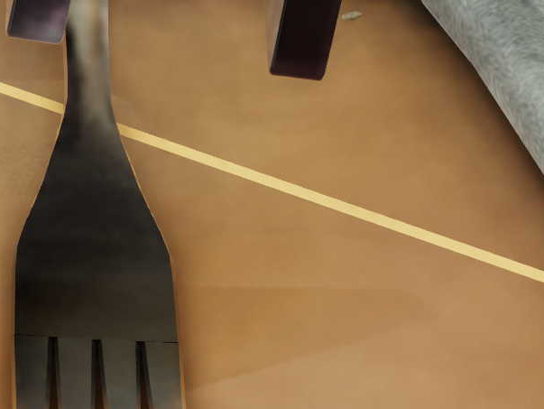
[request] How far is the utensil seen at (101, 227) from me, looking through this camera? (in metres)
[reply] 0.43
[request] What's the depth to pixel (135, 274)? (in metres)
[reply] 0.43
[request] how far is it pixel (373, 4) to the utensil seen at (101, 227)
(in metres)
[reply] 0.08
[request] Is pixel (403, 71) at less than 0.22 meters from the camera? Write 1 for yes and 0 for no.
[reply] 0
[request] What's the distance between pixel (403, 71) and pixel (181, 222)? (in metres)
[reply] 0.05
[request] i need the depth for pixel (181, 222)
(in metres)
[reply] 0.45
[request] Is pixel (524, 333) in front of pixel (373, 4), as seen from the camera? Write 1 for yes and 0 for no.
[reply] 1
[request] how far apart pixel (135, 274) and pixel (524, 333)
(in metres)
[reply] 0.05
